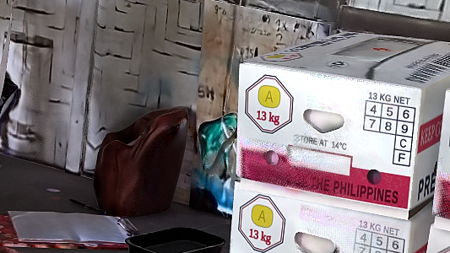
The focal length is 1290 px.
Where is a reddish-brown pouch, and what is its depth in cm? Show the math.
Pixel: (148, 158)
Edge pixels: (98, 150), (181, 167)
Size in pixels = √((181 − 98)² + (167 − 150)²) = 85 px
Physical size ≈ 19.5 cm
Distance = focal length × physical size ÷ size in pixels = 1290 × 19.5 ÷ 85 = 295.9 cm
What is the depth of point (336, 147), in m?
2.254
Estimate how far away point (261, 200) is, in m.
2.368
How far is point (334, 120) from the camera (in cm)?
226.6
